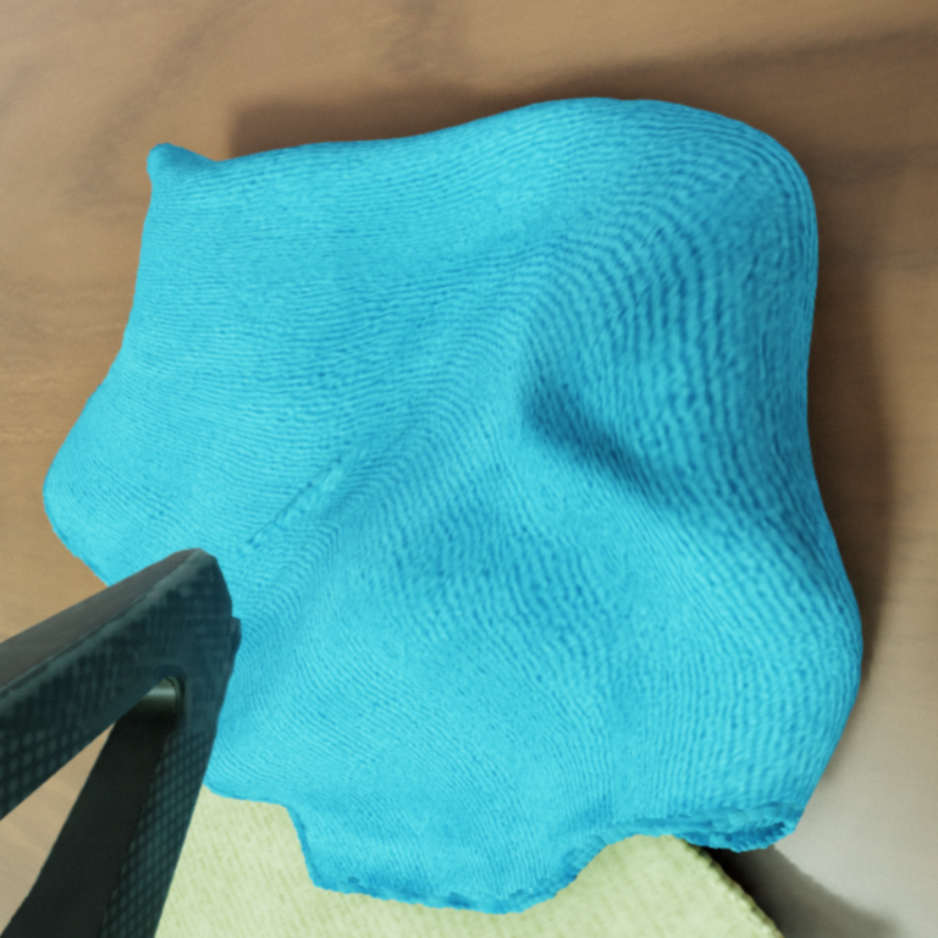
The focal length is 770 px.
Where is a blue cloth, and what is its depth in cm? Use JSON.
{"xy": [596, 369], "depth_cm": 11.0}
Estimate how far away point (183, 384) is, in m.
0.180
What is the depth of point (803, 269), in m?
0.109
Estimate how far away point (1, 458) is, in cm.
29.0
